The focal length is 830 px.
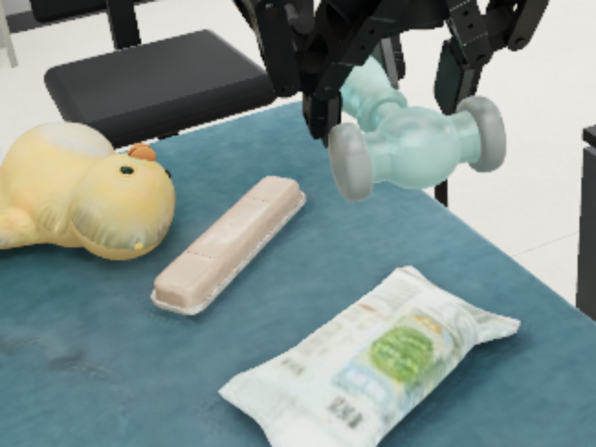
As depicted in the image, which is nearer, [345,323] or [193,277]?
[345,323]

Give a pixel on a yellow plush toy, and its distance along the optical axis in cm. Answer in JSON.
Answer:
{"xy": [101, 187], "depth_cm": 73.9}

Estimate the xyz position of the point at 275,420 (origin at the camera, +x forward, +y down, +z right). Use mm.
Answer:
(566, 128, -14)

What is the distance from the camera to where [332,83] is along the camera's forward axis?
356 mm

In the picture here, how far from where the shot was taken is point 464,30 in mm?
344

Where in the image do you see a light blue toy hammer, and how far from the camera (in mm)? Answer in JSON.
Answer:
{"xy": [404, 154], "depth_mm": 349}

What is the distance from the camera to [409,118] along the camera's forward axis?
0.353 m

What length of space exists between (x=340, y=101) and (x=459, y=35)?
6.0 cm

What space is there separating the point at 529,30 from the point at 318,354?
299 mm

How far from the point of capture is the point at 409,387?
1.844ft

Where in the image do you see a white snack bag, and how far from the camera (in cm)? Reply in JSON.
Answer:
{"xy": [332, 422], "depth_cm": 55.1}

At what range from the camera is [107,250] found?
753 mm

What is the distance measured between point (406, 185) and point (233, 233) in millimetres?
404

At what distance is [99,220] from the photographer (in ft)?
2.419

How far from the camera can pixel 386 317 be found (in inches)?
23.50

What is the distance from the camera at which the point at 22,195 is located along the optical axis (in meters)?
0.779

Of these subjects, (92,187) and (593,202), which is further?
(593,202)

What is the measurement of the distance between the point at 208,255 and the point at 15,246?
201 mm

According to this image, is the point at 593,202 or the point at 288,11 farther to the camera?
the point at 593,202

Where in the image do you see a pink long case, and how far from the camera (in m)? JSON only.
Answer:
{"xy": [222, 255], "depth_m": 0.726}

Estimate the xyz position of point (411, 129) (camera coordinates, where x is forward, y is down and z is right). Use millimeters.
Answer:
(350, -40, 48)
